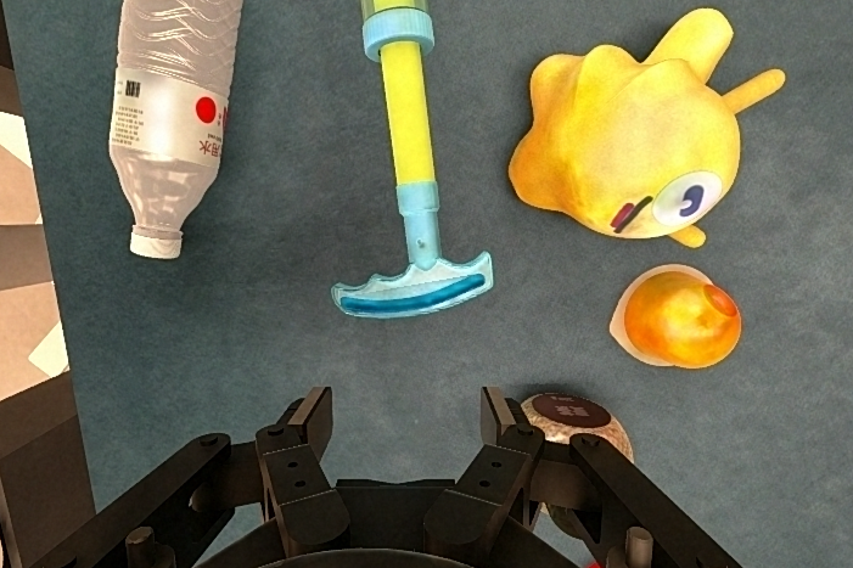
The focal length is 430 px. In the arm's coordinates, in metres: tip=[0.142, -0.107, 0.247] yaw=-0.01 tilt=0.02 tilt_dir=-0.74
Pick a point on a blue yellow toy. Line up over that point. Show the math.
Blue yellow toy: at (425, 277)
Spot straight below the gripper: (411, 310)
Gap right in the picture: about 0.009 m
Gap up in the picture: about 0.051 m
Picture right, in the arm's axes = (cos(yaw), sin(yaw)) = (cos(-0.01), sin(-0.01)) = (1.000, -0.010)
Picture up, in the arm's axes = (-sin(yaw), cos(yaw)) = (0.010, 1.000)
Move = gap right * picture right + gap up * picture up = 0.009 * (1.000, -0.010) + 0.051 * (0.010, 1.000) = (0.010, 0.051) m
Target = tip + move = (0.142, -0.107) + (0.010, 0.051) = (0.152, -0.056) m
Length of the move = sqrt(0.010^2 + 0.051^2) = 0.052 m
Already lined up (within 0.02 m)? 0.052 >= 0.02, so no
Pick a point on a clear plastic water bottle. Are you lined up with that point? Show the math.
Clear plastic water bottle: at (184, 155)
Spot straight below the gripper: (411, 310)
Gap right in the picture: about -0.150 m
Gap up in the picture: about 0.121 m
Picture right, in the arm's axes = (cos(yaw), sin(yaw)) = (cos(-0.01), sin(-0.01)) = (1.000, -0.010)
Picture up, in the arm's axes = (-sin(yaw), cos(yaw)) = (0.010, 1.000)
Move = gap right * picture right + gap up * picture up = -0.150 * (1.000, -0.010) + 0.121 * (0.010, 1.000) = (-0.149, 0.122) m
Target = tip + move = (0.142, -0.107) + (-0.149, 0.122) = (-0.007, 0.015) m
Length of the move = sqrt((-0.149)^2 + 0.122^2) = 0.193 m
Lined up (within 0.02 m)? 0.193 >= 0.02, so no
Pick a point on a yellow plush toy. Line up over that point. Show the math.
Yellow plush toy: at (652, 161)
Spot straight below the gripper: (411, 310)
Gap right in the picture: about 0.143 m
Gap up in the picture: about 0.111 m
Picture right, in the arm's axes = (cos(yaw), sin(yaw)) = (cos(-0.01), sin(-0.01)) = (1.000, -0.010)
Picture up, in the arm's axes = (-sin(yaw), cos(yaw)) = (0.010, 1.000)
Move = gap right * picture right + gap up * picture up = 0.143 * (1.000, -0.010) + 0.111 * (0.010, 1.000) = (0.144, 0.110) m
Target = tip + move = (0.142, -0.107) + (0.144, 0.110) = (0.286, 0.003) m
Length of the move = sqrt(0.144^2 + 0.110^2) = 0.181 m
Already lined up (within 0.02 m)? 0.181 >= 0.02, so no
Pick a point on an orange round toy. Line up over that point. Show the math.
Orange round toy: at (677, 304)
Spot straight below the gripper: (411, 310)
Gap right in the picture: about 0.201 m
Gap up in the picture: about 0.014 m
Picture right, in the arm's axes = (cos(yaw), sin(yaw)) = (cos(-0.01), sin(-0.01)) = (1.000, -0.010)
Picture up, in the arm's axes = (-sin(yaw), cos(yaw)) = (0.010, 1.000)
Move = gap right * picture right + gap up * picture up = 0.201 * (1.000, -0.010) + 0.014 * (0.010, 1.000) = (0.201, 0.012) m
Target = tip + move = (0.142, -0.107) + (0.201, 0.012) = (0.343, -0.095) m
Length of the move = sqrt(0.201^2 + 0.012^2) = 0.201 m
Already lined up (within 0.02 m)? 0.201 >= 0.02, so no
